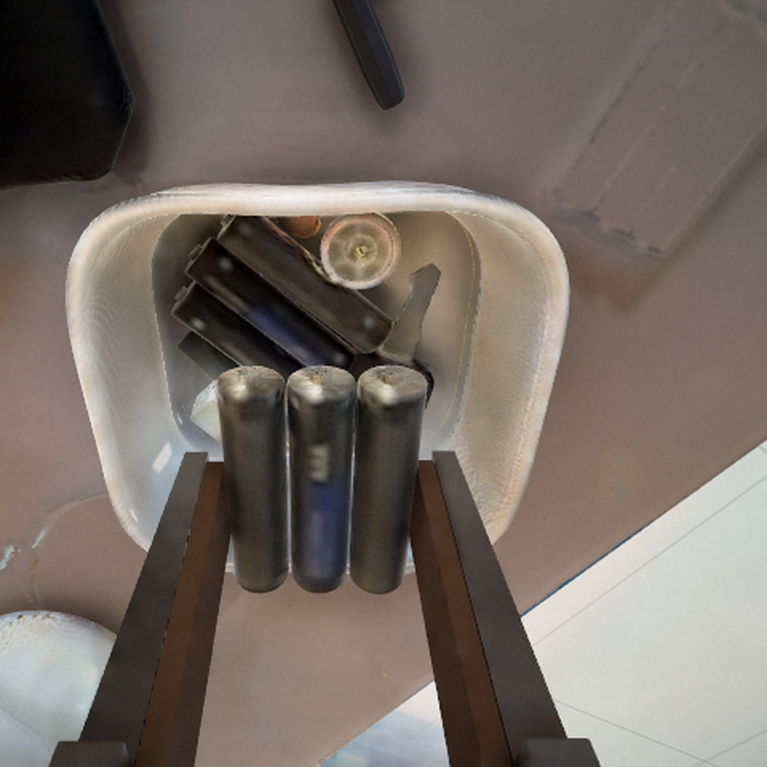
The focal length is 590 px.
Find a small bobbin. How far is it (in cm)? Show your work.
Location: (374, 237)
Edges: (321, 254), (400, 248)
Size in the image = sqrt((400 - 321)^2 + (254 - 248)^2) = 79 px
Real size ≈ 1.7 cm
Depth = focal length * real size / size in the image = 590 * 1.7 / 79 = 12.7 cm
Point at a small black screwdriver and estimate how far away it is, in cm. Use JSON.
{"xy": [387, 96], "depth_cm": 11.5}
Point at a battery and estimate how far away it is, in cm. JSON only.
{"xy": [373, 321], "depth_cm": 13.3}
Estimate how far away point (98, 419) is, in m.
0.111
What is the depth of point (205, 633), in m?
0.078
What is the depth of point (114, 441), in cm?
11.7
